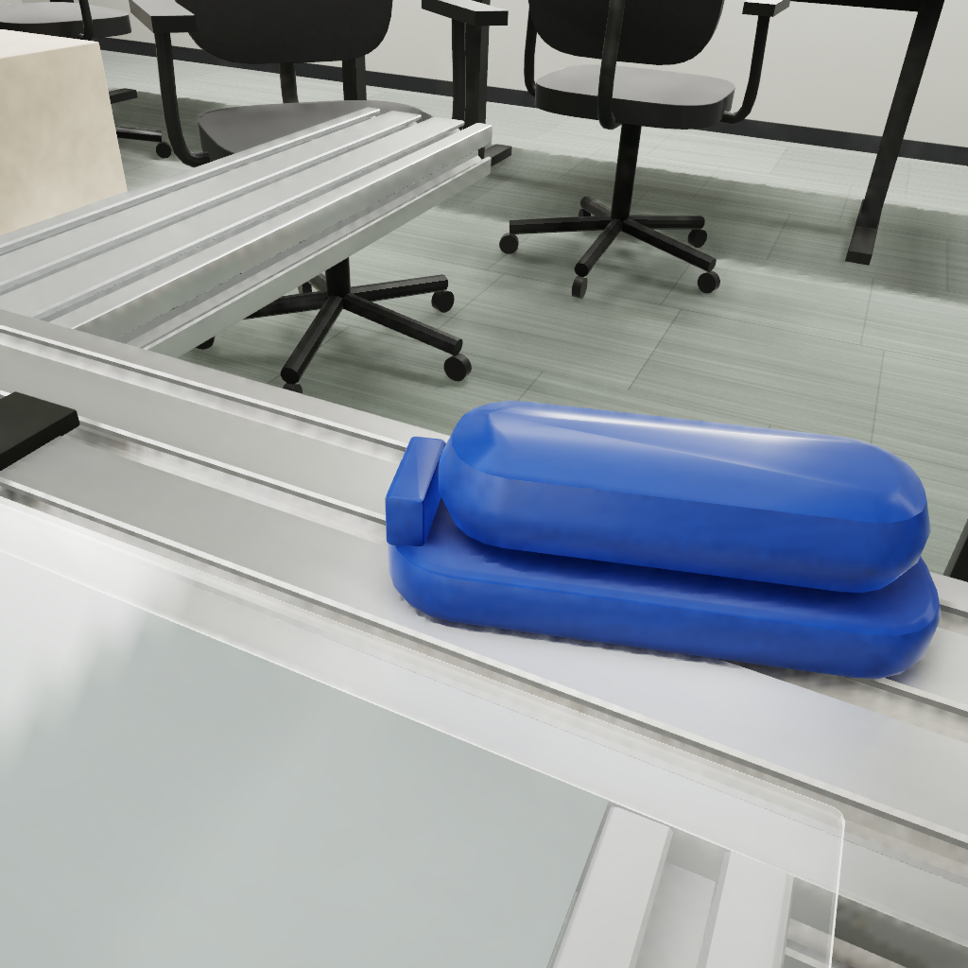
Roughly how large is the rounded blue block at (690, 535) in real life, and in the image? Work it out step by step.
Physical size ~ 10.0 cm
Endpoints: (386, 493), (928, 568)
Size in pixels = sqrt((928 - 386)**2 + (568 - 493)**2) = 547 px
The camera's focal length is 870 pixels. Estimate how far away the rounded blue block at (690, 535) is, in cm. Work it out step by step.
Distance from the camera = focal length * physical size / size in pixels = 870 * 10.0 / 547 = 15.9 cm
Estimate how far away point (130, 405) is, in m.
0.24
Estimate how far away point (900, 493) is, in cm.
15.5
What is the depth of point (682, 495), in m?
0.15
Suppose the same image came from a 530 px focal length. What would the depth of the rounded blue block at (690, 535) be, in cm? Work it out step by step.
Distance from the camera = focal length * physical size / size in pixels = 530 * 10.0 / 547 = 9.7 cm
